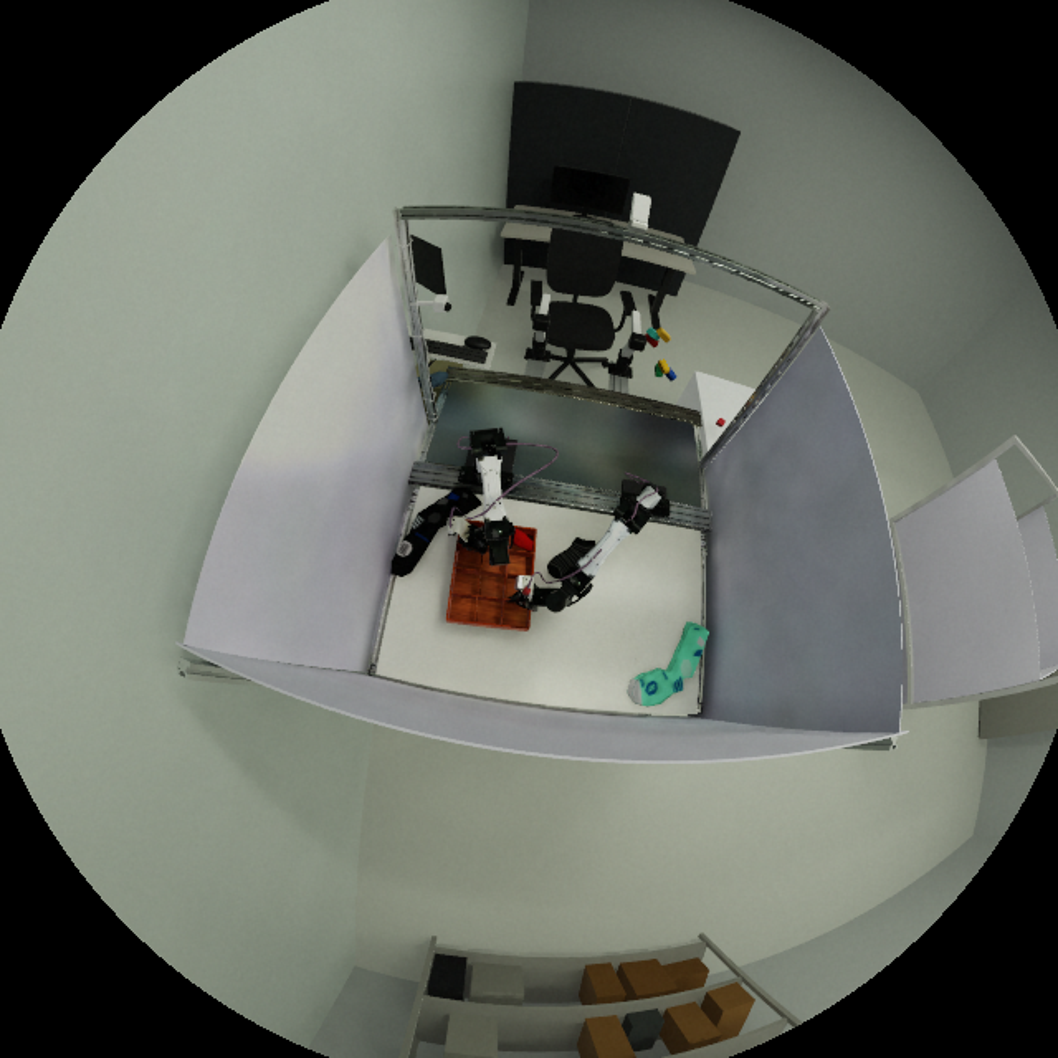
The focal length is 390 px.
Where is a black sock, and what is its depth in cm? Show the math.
Pixel: (409, 544)
Edges: (391, 565), (469, 489)
Apparent span = √((469 - 391)² + (565 - 489)²) = 109 px
True span ≈ 39.3 cm
Distance = focal length · true span / apparent span = 390 · 39.3 / 109 = 140.6 cm
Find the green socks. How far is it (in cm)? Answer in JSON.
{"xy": [695, 638], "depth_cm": 126.4}
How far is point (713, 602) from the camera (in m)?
1.333
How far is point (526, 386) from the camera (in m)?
1.640
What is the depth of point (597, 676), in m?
1.210
